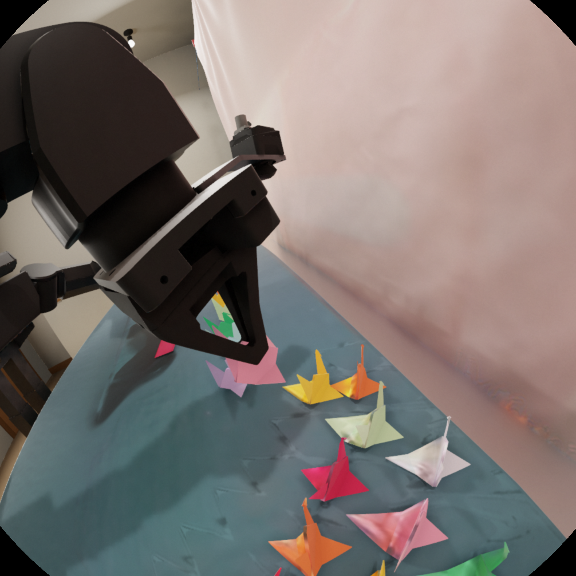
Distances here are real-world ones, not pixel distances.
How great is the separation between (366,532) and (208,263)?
172 mm

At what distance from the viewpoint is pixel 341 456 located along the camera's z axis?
132mm

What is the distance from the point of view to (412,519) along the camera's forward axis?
0.09 meters

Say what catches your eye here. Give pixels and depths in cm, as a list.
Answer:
- pink crane (410, 527): 8.6 cm
- yellow crane (312, 393): 20.1 cm
- orange crane (369, 387): 20.1 cm
- pale green crane (369, 426): 14.8 cm
- red crane (336, 482): 13.0 cm
- white crane (436, 455): 12.2 cm

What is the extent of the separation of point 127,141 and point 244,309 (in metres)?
0.10

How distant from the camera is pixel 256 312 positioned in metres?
0.15

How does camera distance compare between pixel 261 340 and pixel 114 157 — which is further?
pixel 261 340

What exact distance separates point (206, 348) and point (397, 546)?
152 mm

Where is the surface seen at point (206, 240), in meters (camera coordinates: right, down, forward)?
(-0.038, -0.022, 0.116)

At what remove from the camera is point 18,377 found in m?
0.37

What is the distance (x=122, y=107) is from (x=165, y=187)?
36 mm

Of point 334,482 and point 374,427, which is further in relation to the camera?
point 374,427

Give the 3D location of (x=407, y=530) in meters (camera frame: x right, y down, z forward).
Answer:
(0.065, 0.132, 0.085)

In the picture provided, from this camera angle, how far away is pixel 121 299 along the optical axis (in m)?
0.11

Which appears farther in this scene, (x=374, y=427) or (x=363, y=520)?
(x=374, y=427)

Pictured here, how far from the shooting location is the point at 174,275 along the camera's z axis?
0.07m

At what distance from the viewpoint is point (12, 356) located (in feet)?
1.19

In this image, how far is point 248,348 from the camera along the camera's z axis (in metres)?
0.15
